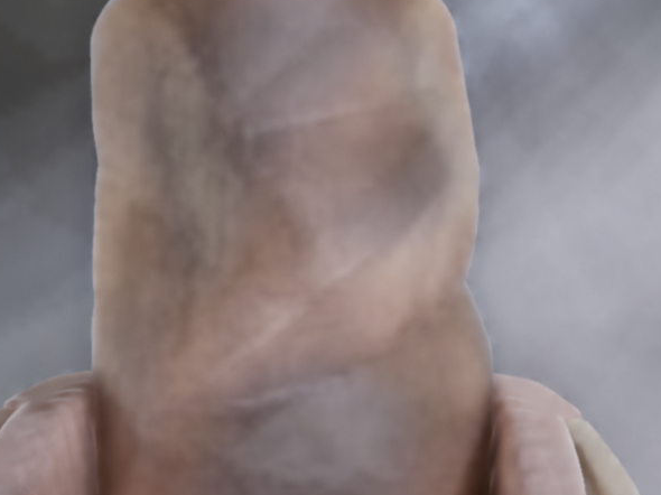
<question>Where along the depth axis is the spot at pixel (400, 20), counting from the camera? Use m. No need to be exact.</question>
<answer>Relative to the camera, the spot at pixel (400, 20) sits at a depth of 0.12 m.</answer>
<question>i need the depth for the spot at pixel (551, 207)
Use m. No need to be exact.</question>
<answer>By my estimate, the spot at pixel (551, 207) is 0.19 m from the camera.</answer>
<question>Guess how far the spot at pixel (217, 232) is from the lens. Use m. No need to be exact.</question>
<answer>The range from the camera to the spot at pixel (217, 232) is 0.12 m.</answer>
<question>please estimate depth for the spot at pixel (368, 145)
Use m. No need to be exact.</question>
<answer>From where the picture was taken, the spot at pixel (368, 145) is about 0.12 m away.</answer>
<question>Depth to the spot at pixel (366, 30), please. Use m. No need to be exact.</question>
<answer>From the lens, the spot at pixel (366, 30) is about 0.12 m away.</answer>
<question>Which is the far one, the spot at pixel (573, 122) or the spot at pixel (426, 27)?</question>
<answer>Ranking the spot at pixel (573, 122) and the spot at pixel (426, 27) by depth, the farther comes out as the spot at pixel (573, 122).</answer>
